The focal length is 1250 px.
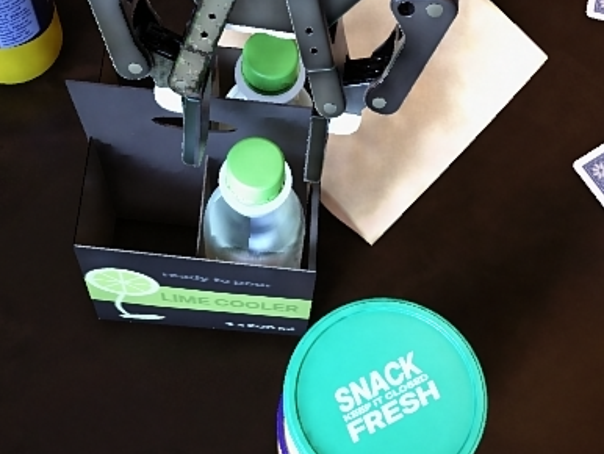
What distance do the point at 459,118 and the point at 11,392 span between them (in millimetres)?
289

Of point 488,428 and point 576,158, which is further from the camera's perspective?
point 576,158

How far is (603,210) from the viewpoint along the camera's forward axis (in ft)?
2.309

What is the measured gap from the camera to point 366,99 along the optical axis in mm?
471

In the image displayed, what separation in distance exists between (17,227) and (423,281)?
224 millimetres

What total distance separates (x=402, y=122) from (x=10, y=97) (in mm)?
224

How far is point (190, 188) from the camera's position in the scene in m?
0.635

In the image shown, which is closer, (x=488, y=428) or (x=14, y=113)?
(x=488, y=428)

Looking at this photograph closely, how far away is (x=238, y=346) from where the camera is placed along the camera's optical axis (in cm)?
66.8

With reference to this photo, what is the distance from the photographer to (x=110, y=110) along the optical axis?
556 mm

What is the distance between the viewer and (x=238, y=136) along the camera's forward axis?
0.567m

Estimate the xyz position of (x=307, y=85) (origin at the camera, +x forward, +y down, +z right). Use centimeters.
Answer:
(63.4, -7.2, 0.3)

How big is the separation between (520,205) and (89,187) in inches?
9.81

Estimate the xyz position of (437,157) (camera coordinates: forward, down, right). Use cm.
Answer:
(70.4, -3.9, 7.6)

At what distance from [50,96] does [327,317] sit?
0.837ft

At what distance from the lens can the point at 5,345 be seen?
26.11 inches

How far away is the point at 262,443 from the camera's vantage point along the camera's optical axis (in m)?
0.651

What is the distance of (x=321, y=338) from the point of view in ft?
1.780

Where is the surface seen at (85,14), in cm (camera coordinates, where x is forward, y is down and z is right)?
(73.2, -12.5, -12.7)

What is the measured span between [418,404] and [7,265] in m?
0.260
